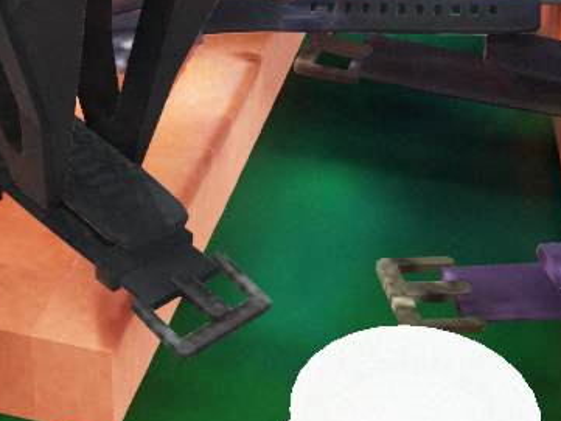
The point at (83, 2) is at a depth of 33.9 cm.
Measured point to point, the point at (373, 354) and the point at (83, 2) are 11.6 cm apart.
In the comparison between the point at (373, 354) and the point at (425, 81), the closer to the camera is the point at (373, 354).
Looking through the camera, the point at (156, 292) is about 37.4 cm away.
Seen from the camera, the point at (185, 297) lies at a depth of 37.5 cm.
